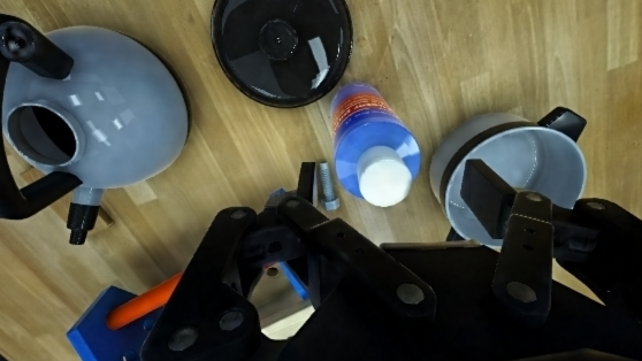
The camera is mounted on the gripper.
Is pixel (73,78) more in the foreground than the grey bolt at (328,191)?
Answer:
Yes.
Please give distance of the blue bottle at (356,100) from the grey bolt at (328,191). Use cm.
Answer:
About 12.8 cm.
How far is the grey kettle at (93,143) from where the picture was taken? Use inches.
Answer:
About 9.3 in.
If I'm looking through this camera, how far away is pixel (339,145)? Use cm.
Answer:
About 18.0 cm.
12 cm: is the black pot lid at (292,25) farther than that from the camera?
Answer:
Yes.
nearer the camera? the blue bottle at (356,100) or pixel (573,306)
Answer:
Pixel (573,306).
